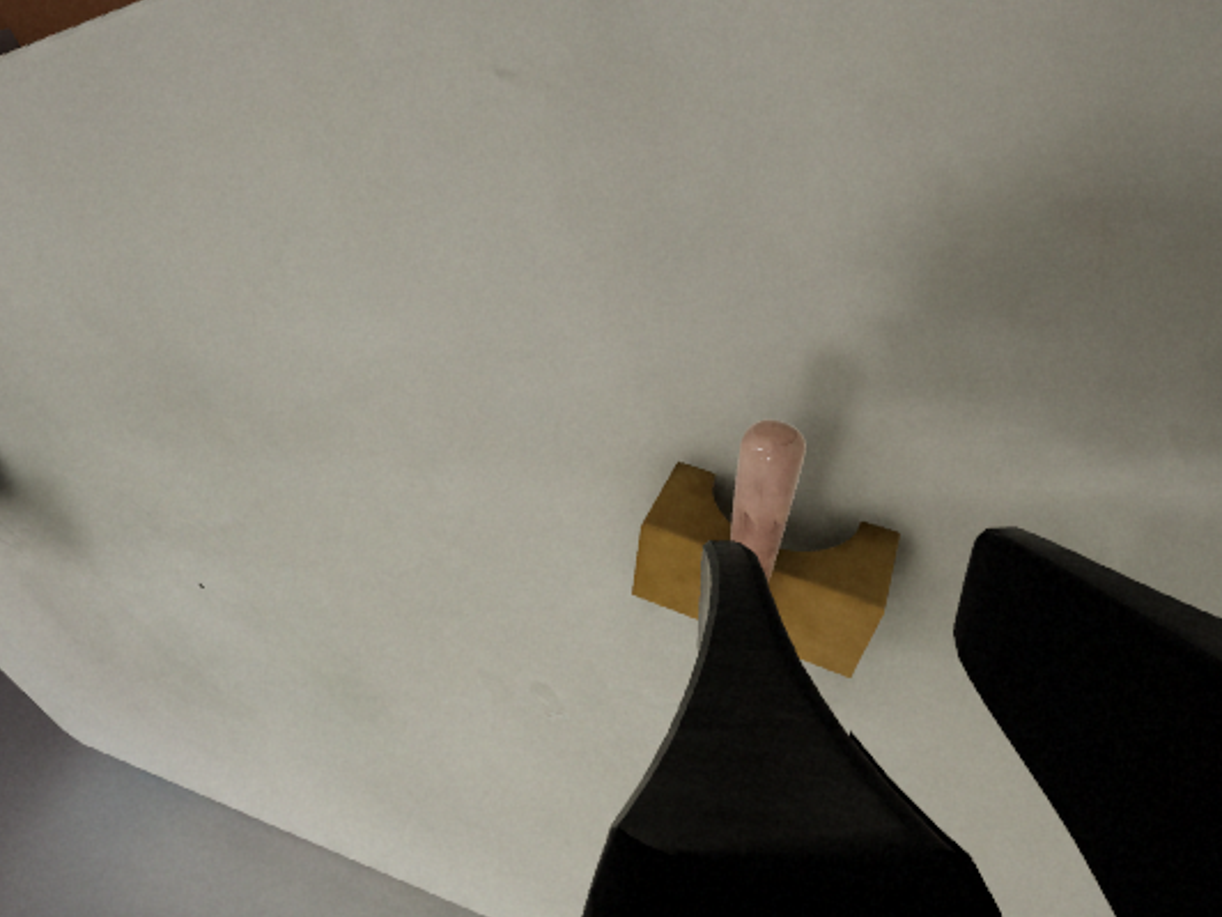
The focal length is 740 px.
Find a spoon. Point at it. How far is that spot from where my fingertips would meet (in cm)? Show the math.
Where the fingertips would meet: at (852, 581), depth ~ 11.5 cm
Spoon: at (752, 502), depth ~ 14.9 cm
Ahead = object depth - fingertip depth = 14.9 - 11.5 = 3.4 cm
Right of the fingertips ~ -0.8 cm
Down from the fingertips ~ -1.1 cm
Distance = sqrt(ahead**2 + right**2 + down**2) = sqrt(3.4**2 + (-0.8)**2 + (-1.1)**2) = 3.7 cm
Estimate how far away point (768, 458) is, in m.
0.140
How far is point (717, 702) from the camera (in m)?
0.069
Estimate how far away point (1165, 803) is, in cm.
7.8
